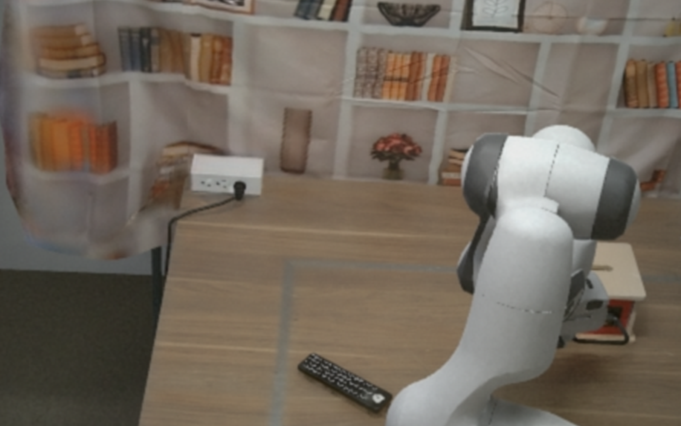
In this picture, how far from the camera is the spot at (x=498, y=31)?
Around 2.5 meters.

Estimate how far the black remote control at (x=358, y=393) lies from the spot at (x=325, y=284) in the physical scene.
Looks like 0.3 meters.

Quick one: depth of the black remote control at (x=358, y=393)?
2.2 meters from the camera.

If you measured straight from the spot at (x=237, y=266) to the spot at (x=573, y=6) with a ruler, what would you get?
0.8 meters

